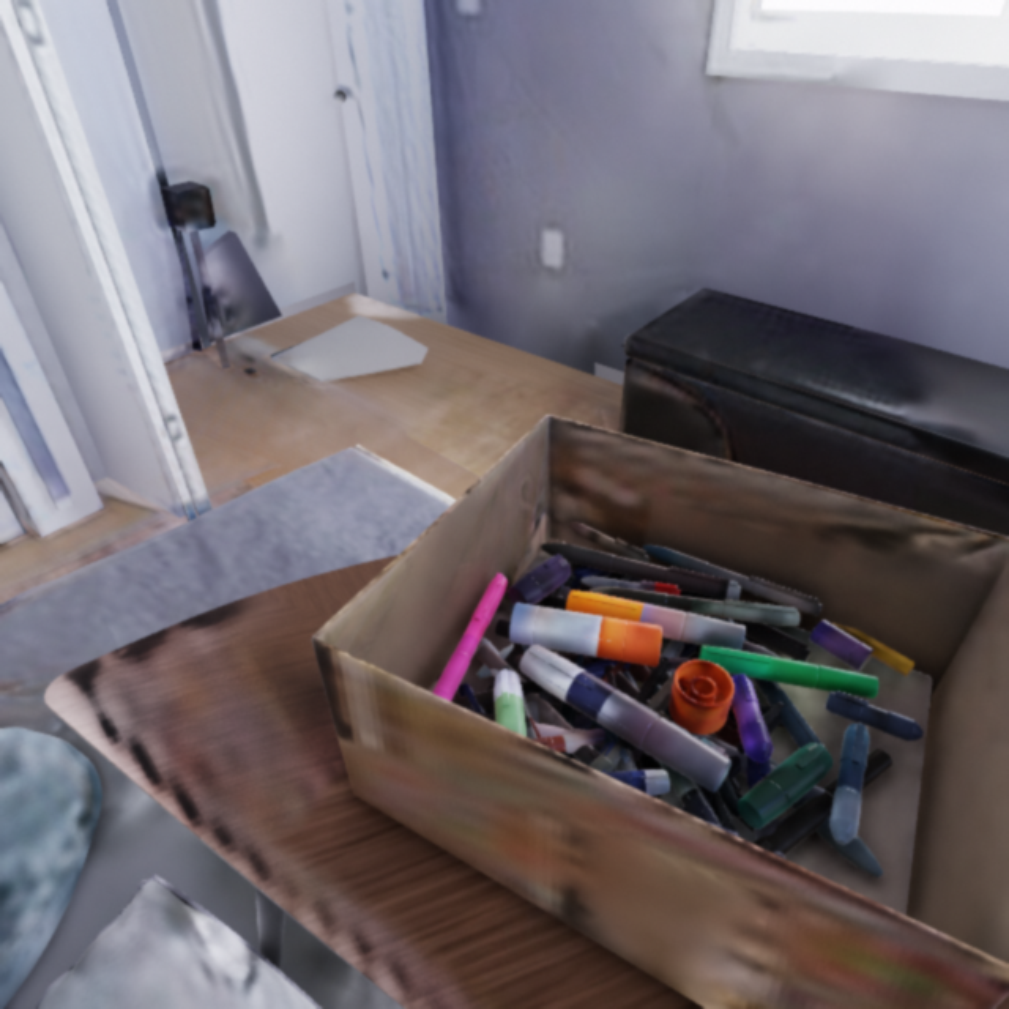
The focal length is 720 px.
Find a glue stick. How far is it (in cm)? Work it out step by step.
Location: (606, 636)
Opposite edges: (510, 621), (660, 646)
Size in pixels = sqrt((660 - 510)^2 + (646 - 621)^2) = 152 px
Real size ≈ 7.2 cm
Distance = focal length * real size / size in pixels = 720 * 7.2 / 152 = 34.1 cm
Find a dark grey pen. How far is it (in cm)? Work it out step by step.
Location: (662, 554)
Opposite edges: (643, 546), (821, 609)
Size in pixels = sqrt((821 - 643)^2 + (609 - 546)^2) = 189 px
Real size ≈ 9.7 cm
Distance = focal length * real size / size in pixels = 720 * 9.7 / 189 = 37.0 cm
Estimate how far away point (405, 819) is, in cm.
31.8
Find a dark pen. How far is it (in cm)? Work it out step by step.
Location: (579, 554)
Opposite edges: (541, 546), (739, 592)
Size in pixels = sqrt((739 - 541)^2 + (592 - 546)^2) = 203 px
Real size ≈ 11.0 cm
Distance = focal length * real size / size in pixels = 720 * 11.0 / 203 = 39.0 cm
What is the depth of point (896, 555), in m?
0.344
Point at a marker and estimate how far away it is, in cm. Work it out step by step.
Location: (574, 680)
Opposite edges: (522, 655), (725, 777)
Size in pixels = sqrt((725 - 522)^2 + (777 - 655)^2) = 237 px
Real size ≈ 10.1 cm
Distance = focal length * real size / size in pixels = 720 * 10.1 / 237 = 30.7 cm
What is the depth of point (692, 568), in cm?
39.8
